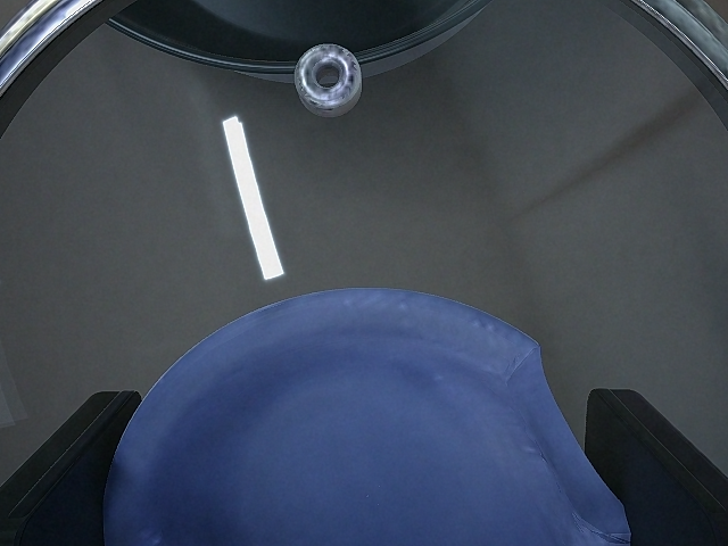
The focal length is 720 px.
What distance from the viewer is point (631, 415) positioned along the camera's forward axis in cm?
8.5

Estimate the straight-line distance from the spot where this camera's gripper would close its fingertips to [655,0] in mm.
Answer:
81

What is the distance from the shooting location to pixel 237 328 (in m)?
0.077

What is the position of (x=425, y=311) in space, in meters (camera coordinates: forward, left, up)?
(0.076, -0.007, -0.004)

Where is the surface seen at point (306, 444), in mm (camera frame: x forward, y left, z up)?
(93, 7, -22)

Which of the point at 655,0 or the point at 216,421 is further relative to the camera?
the point at 655,0

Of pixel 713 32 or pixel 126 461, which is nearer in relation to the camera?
pixel 126 461

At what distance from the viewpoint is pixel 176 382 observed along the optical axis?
7.8 centimetres

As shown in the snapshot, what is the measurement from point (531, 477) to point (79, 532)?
2.07 inches

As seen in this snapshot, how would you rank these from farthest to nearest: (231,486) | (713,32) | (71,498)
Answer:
(713,32), (231,486), (71,498)

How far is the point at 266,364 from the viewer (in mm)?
81

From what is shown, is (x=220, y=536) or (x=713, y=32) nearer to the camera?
(x=220, y=536)

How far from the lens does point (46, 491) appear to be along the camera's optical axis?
6.7 centimetres

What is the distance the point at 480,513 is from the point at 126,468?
4.5 centimetres

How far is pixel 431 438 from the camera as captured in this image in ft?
0.305

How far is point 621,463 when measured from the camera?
8.5 centimetres

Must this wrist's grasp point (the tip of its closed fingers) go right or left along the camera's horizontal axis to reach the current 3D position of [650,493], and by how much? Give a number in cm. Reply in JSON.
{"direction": "right", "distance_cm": 3.0}

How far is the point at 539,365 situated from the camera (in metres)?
0.082

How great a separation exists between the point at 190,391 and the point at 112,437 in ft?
0.046

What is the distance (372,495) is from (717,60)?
86 millimetres

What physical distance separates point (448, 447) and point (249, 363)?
3.0cm

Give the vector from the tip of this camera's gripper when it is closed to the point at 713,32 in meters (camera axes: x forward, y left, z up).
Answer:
(0.011, -0.056, 0.063)

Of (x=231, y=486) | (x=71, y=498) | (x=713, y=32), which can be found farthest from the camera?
(x=713, y=32)

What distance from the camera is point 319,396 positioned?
0.091 metres

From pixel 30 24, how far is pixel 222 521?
0.083 meters

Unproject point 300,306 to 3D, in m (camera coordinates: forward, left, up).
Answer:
(0.076, 0.007, -0.004)
